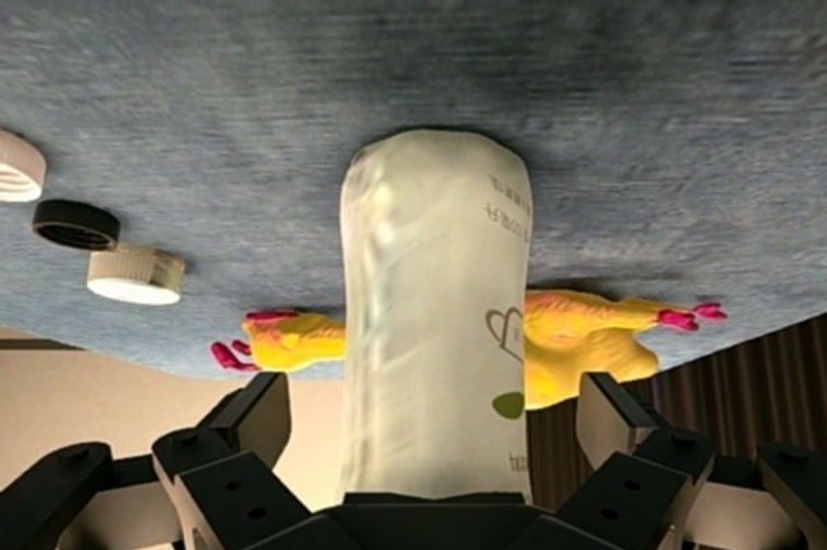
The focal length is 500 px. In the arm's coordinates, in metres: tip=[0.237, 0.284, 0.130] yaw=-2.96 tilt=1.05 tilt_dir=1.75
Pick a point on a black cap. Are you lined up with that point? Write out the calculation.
Black cap: at (60, 222)
Going straight down, the gripper lands at: (435, 169)
Gap right in the picture ≈ -0.142 m
Gap up in the picture ≈ -0.022 m
Picture right, in the arm's axes = (cos(yaw), sin(yaw)) = (cos(-2.96), sin(-2.96)) = (-0.984, -0.181)
Picture up, in the arm's axes = (-sin(yaw), cos(yaw)) = (0.181, -0.984)
Move = gap right × picture right + gap up × picture up = -0.142 × (-0.984, -0.181) + (-0.022) × (0.181, -0.984) = (0.136, 0.047) m
New position = tip + move = (0.237, 0.284) + (0.136, 0.047) = (0.373, 0.331) m
Length of the move = √(0.136² + 0.047²) = 0.144 m
Lined up (within 0.02 m)? 0.144 ≥ 0.02, so no
